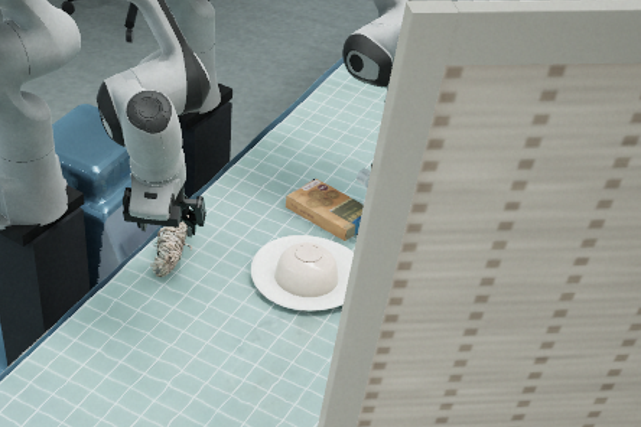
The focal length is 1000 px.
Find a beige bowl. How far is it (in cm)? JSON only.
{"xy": [298, 279], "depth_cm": 175.6}
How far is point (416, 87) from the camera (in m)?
0.586
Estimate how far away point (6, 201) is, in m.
1.865
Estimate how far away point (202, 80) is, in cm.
157.0
